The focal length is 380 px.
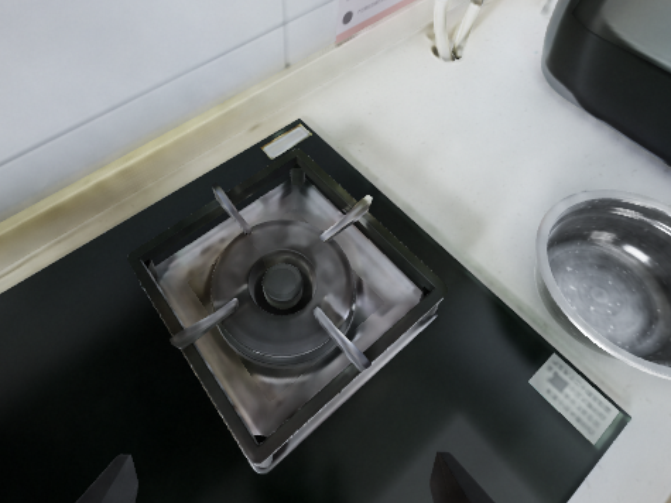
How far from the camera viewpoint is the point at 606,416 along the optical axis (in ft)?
1.205

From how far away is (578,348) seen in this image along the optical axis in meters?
0.400

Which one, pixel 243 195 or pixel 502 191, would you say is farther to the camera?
pixel 502 191

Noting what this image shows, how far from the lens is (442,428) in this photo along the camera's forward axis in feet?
1.141

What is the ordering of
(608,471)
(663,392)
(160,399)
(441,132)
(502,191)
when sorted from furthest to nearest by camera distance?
(441,132) > (502,191) > (663,392) > (608,471) > (160,399)

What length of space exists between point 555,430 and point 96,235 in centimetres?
48.4

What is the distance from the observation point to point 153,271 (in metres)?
0.348

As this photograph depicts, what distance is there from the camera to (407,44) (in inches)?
22.96

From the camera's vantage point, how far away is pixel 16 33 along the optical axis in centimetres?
23.8

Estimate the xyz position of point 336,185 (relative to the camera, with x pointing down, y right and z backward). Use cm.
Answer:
(-6.8, -0.3, -37.3)

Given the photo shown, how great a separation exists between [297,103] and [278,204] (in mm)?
180

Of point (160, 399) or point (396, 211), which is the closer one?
point (160, 399)

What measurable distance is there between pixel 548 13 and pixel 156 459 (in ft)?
2.661

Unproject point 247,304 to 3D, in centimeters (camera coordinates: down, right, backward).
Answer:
(4.5, -8.3, -33.4)

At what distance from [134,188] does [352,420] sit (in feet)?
1.132

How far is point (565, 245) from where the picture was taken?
0.444 m

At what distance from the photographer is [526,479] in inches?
13.38
